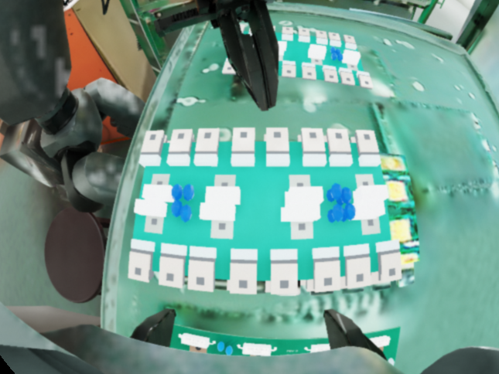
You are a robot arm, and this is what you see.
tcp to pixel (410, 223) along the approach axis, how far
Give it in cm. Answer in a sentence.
The forward distance from the fingertips along the gripper's axis to pixel (410, 223) is 3.6 cm.

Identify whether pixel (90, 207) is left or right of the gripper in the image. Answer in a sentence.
In this image, pixel (90, 207) sits on the gripper's left.

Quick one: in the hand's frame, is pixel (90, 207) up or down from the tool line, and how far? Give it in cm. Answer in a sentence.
The up/down offset of pixel (90, 207) from the tool axis, in gripper coordinates, is 2.4 cm down.

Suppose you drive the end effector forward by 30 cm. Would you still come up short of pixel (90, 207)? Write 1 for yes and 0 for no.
0

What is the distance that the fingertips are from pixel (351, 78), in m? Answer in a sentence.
The straight-line distance between the gripper tips and pixel (351, 78) is 0.237 m.

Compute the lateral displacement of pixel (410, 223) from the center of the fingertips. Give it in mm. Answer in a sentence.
The arm's lateral step to align the jaws with pixel (410, 223) is 116 mm right.

